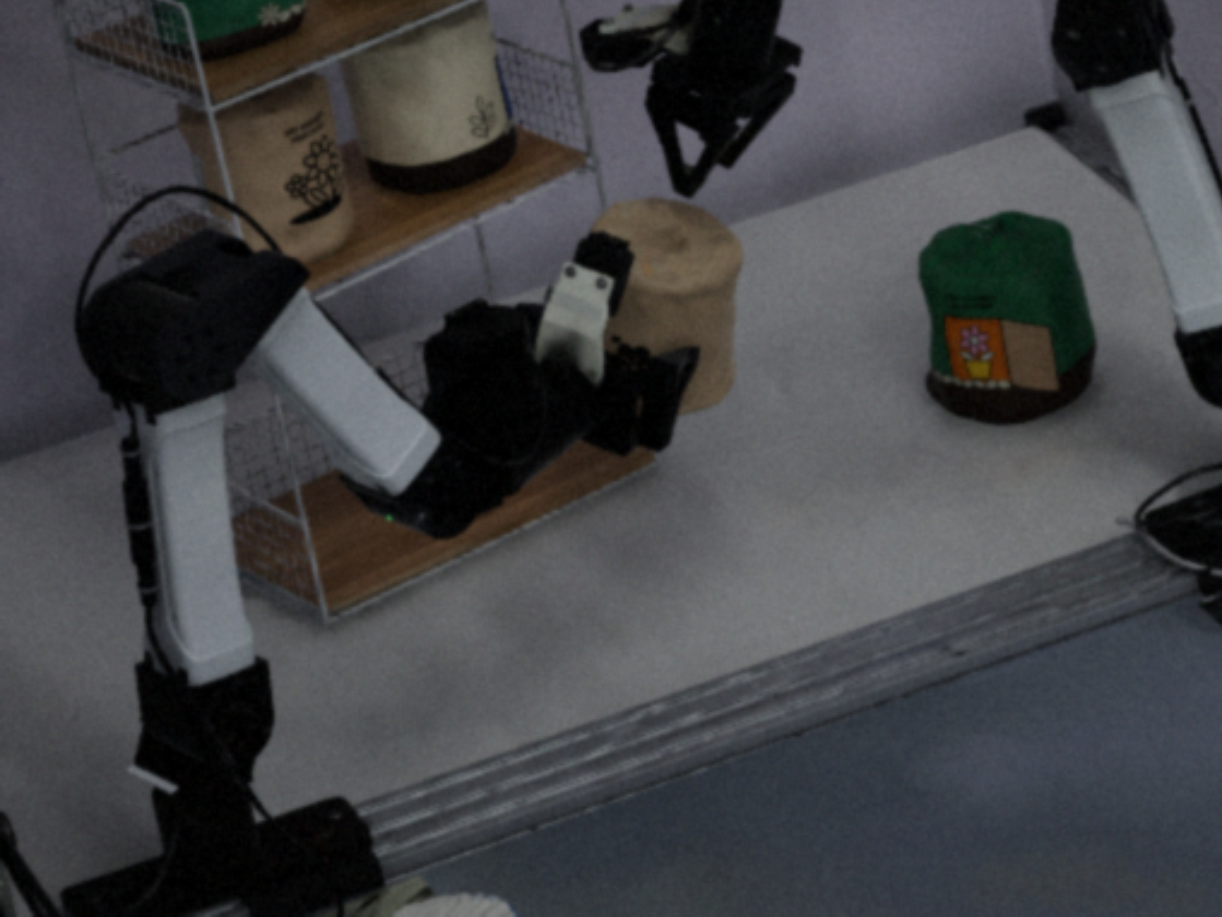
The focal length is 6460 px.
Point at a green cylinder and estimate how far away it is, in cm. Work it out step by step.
Position in the image: (1013, 299)
Endpoints: (1003, 212), (1013, 423)
Span in the image = √((1013 - 1003)² + (423 - 212)²) = 211 px
Physical span ≈ 15.5 cm
Depth = focal length · physical span / span in the image = 6460 · 15.5 / 211 = 474.5 cm
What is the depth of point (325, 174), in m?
4.59
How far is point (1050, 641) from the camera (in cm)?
443.6
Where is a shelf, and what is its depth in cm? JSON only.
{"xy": [386, 229], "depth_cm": 463.4}
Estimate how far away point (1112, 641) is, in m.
4.43
